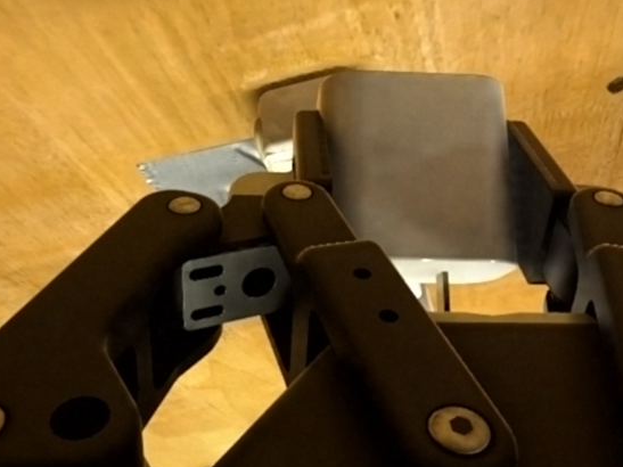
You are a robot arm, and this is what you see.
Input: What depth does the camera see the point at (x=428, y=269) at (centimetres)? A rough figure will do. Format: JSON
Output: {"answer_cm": 15}
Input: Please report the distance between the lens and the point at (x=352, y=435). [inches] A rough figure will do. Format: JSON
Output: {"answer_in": 3}
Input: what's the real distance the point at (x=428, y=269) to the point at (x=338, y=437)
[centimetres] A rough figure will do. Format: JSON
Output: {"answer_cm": 8}
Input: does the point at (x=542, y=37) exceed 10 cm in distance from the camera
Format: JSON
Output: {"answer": true}
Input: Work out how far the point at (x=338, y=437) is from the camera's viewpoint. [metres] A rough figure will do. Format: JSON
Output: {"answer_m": 0.08}
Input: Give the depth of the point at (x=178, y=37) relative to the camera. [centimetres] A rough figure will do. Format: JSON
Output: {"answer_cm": 23}
